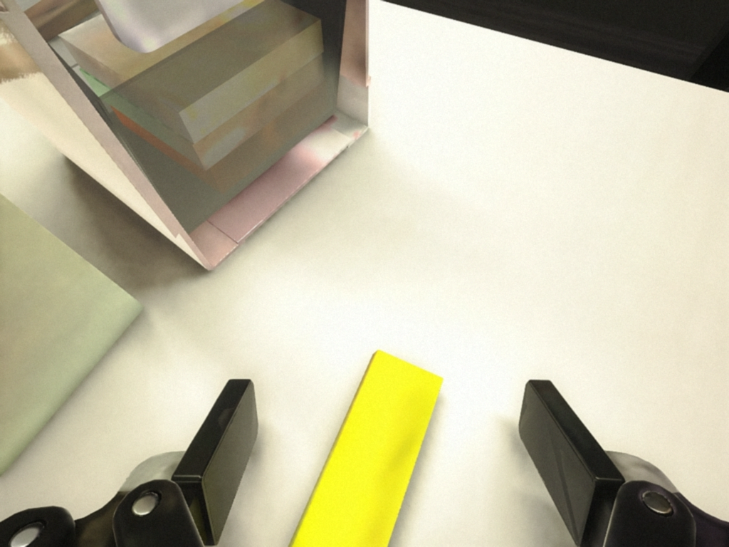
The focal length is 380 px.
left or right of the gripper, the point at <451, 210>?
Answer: Right, I think.
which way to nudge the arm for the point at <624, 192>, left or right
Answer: Right, as far as I can tell.
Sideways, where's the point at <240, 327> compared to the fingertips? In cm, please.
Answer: For the point at <240, 327>: 5.6 cm left.
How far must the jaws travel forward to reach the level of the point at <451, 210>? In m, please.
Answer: Something like 0.067 m.
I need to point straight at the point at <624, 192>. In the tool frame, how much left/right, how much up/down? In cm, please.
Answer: It's 12.1 cm right and 5.3 cm up.
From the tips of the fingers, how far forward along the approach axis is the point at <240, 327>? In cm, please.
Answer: 2.2 cm ahead.
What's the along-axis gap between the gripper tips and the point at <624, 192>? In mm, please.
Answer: It's 76 mm.
